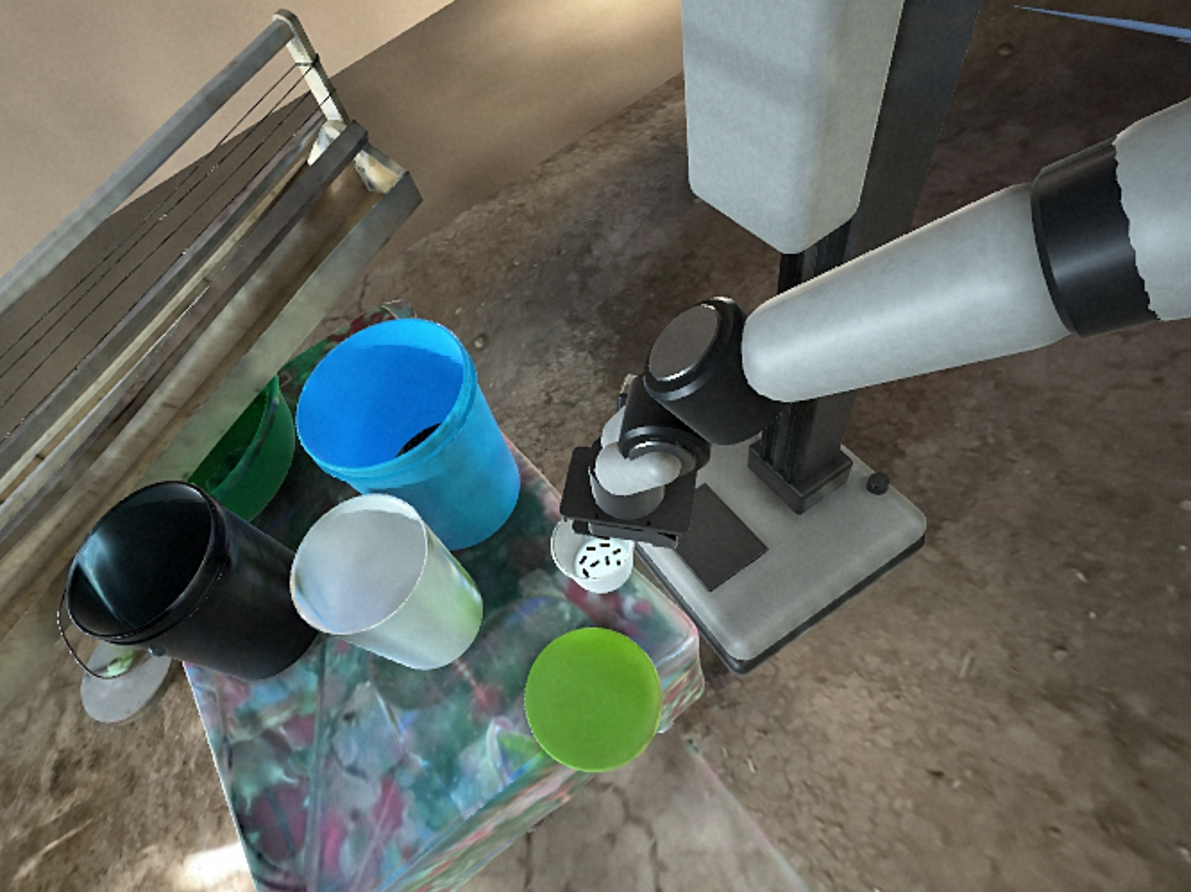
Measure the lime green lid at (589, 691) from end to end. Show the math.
True size ≈ 13.5 cm
Opposite edges: (561, 635), (625, 764)
Apparent size = √((625 − 561)² + (764 − 635)²) = 144 px
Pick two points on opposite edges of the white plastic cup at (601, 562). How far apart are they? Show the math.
True size ≈ 8.9 cm
Opposite edges: (551, 545), (631, 572)
Apparent size = √((631 − 551)² + (572 − 545)²) = 84 px
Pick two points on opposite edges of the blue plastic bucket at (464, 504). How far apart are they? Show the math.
True size ≈ 25.5 cm
Opposite edges: (323, 359), (520, 485)
Apparent size = √((520 − 323)² + (485 − 359)²) = 234 px
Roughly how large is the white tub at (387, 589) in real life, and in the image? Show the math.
True size ≈ 19.9 cm
Opposite edges: (316, 522), (453, 659)
Apparent size = √((453 − 316)² + (659 − 522)²) = 194 px
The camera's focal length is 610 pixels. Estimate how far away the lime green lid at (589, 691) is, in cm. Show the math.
Depth = focal length × true size / apparent size = 610 × 13.5 / 144 = 57.2 cm
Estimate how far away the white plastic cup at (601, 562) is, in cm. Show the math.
Depth = focal length × true size / apparent size = 610 × 8.9 / 84 = 64.6 cm
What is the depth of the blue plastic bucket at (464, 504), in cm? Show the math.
Depth = focal length × true size / apparent size = 610 × 25.5 / 234 = 66.5 cm
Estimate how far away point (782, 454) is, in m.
1.160
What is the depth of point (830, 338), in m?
0.267
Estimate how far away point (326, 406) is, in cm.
64.5
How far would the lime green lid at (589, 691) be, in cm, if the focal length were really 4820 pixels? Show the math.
Depth = focal length × true size / apparent size = 4820 × 13.5 / 144 = 451.9 cm
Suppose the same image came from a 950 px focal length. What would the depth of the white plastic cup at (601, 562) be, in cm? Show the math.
Depth = focal length × true size / apparent size = 950 × 8.9 / 84 = 100.7 cm
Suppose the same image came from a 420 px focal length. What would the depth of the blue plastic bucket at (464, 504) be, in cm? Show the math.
Depth = focal length × true size / apparent size = 420 × 25.5 / 234 = 45.8 cm
